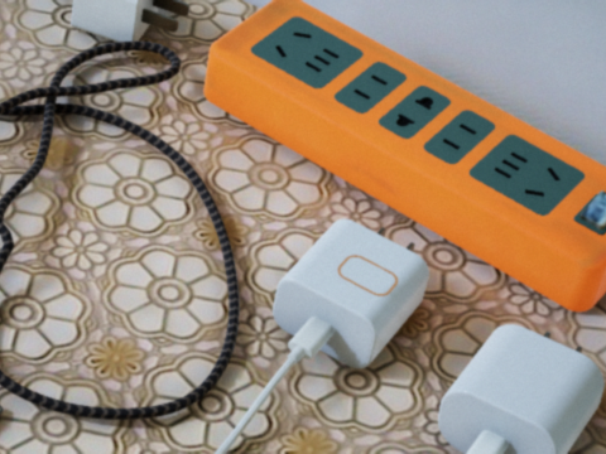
Taking depth into account, what's the distance between the black braided cable at pixel (58, 91) and the white charger at pixel (336, 309)?
A) 0.161 m
B) 0.107 m
C) 0.072 m
A
How far away does the spot at (318, 322) sit from the point where this was shot?
A) 2.246 m
B) 1.254 m
C) 0.700 m
C
Estimate the true distance between the orange power strip at pixel (572, 202) and the spot at (309, 447).
A) 0.152 m
B) 0.091 m
C) 0.055 m
A
Could you tell me how far apart the spot at (373, 353) and the spot at (524, 334) really are?
A) 0.023 m
B) 0.036 m
C) 0.083 m
D) 0.055 m
D
Say the depth of the black braided cable at pixel (58, 91).
A) 0.778 m
B) 1.162 m
C) 0.520 m
A
camera to the white charger at pixel (336, 309) distance pls
A) 1.375 m
B) 0.695 m
B
More than 0.3 m between the camera and the spot at (309, 447)?
A) Yes
B) No
A
Work out how far the spot at (308, 397) is from the spot at (95, 378).
A) 0.206 m
B) 0.125 m
C) 0.046 m
D) 0.076 m
D
